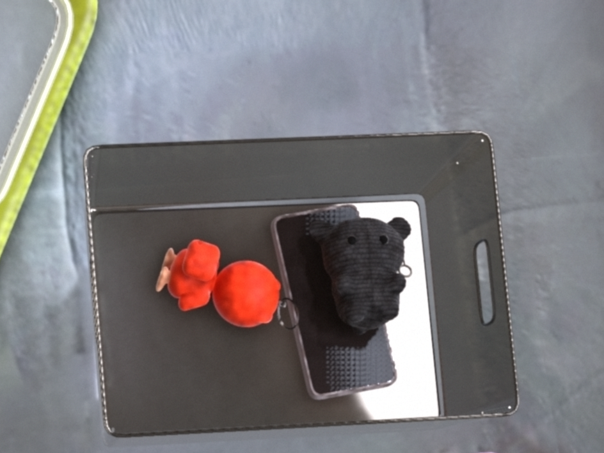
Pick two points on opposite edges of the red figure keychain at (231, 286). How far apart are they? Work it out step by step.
Physical size ≈ 4.3 cm
Endpoints: (222, 317), (240, 261)
Size in the image = √((240 - 222)² + (317 - 261)²) = 59 px
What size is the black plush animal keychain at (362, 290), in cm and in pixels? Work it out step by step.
Physical size ≈ 8.3 cm
Endpoints: (359, 217), (365, 331)
Size in the image = √((365 - 359)² + (331 - 217)²) = 114 px
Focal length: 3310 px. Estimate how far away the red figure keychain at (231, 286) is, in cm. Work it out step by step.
Distance from the camera = focal length · physical size / size in the image = 3310 · 4.3 / 59 = 241.2 cm
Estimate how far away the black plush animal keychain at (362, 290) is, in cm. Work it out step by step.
Distance from the camera = focal length · physical size / size in the image = 3310 · 8.3 / 114 = 241.0 cm
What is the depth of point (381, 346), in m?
2.42
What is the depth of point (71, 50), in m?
2.42
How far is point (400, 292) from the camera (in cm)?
238.0
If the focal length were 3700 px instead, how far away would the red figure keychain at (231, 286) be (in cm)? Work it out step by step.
Distance from the camera = focal length · physical size / size in the image = 3700 · 4.3 / 59 = 269.7 cm
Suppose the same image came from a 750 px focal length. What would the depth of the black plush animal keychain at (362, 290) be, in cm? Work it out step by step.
Distance from the camera = focal length · physical size / size in the image = 750 · 8.3 / 114 = 54.6 cm
